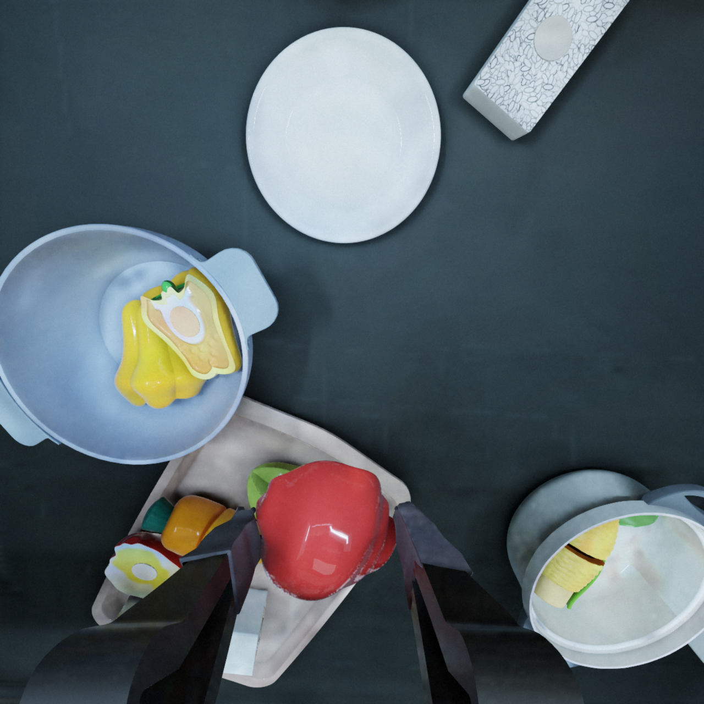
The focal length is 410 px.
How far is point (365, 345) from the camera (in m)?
0.253
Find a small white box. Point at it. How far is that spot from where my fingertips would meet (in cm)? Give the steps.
Where the fingertips would meet: at (329, 518), depth ≈ 15.2 cm
Small white box: at (532, 86), depth ≈ 19.5 cm
Ahead = object depth - fingertip depth = 19.5 - 15.2 = 4.3 cm
Right of the fingertips ≈ 9.4 cm
Down from the fingertips ≈ -18.9 cm
Distance = sqrt(ahead^2 + right^2 + down^2) = sqrt(4.3^2 + 9.4^2 + (-18.9)^2) = 21.5 cm
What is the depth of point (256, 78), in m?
0.210
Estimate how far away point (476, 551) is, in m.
0.301
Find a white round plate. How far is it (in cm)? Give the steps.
Position in the image: (333, 162)
Edge pixels: (245, 135), (440, 135)
Span in pixels = 440 - 245 = 195 px
Actual span ≈ 9.9 cm
Distance from the camera = focal length * actual span / span in pixels = 410 * 9.9 / 195 = 20.8 cm
